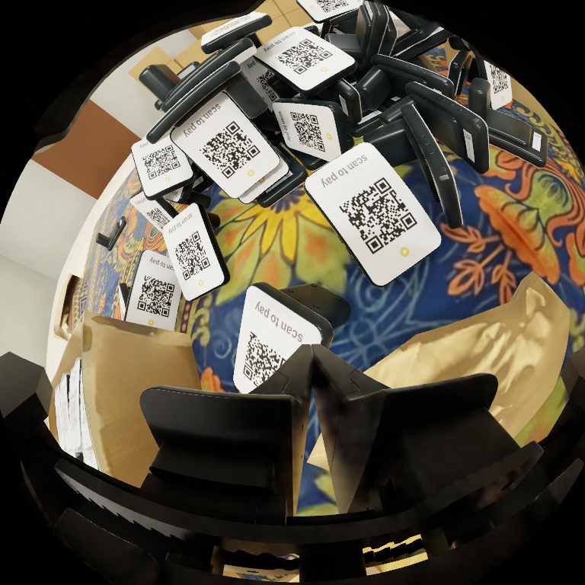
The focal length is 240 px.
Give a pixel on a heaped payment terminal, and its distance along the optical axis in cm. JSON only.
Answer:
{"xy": [212, 135], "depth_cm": 26.3}

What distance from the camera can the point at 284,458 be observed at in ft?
0.121

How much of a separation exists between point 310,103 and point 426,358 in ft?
1.114

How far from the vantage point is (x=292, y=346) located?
206 millimetres

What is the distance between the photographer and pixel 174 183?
1.171ft

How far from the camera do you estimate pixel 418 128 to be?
0.615 ft

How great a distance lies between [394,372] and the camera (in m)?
0.199

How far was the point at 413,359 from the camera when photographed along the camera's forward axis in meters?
0.192

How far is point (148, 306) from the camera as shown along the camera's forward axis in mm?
369

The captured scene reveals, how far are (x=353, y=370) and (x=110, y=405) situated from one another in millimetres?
265

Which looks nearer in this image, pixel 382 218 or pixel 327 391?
pixel 327 391

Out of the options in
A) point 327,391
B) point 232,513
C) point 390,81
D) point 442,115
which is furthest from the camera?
point 390,81

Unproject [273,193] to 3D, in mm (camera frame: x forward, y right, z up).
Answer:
(371, -32, 166)

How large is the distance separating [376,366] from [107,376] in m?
0.297

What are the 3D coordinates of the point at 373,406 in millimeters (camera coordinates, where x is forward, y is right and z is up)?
(37, 15, -20)

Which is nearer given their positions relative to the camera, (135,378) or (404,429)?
(404,429)

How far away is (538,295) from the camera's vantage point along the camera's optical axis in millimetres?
138

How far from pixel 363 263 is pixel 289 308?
3.88 inches
